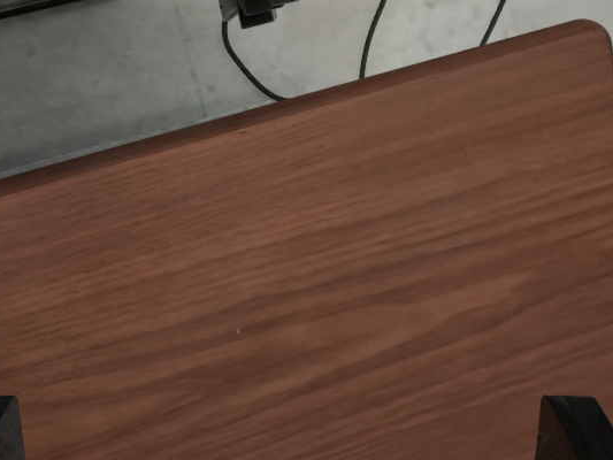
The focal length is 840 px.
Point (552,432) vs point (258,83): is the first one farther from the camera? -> no
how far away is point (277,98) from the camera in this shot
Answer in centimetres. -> 117.8 cm
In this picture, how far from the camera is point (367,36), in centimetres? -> 119.7 cm
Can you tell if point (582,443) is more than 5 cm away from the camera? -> yes
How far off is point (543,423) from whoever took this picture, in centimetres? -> 12.3 cm
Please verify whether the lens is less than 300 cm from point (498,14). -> yes
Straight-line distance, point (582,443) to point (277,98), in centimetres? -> 109.1 cm
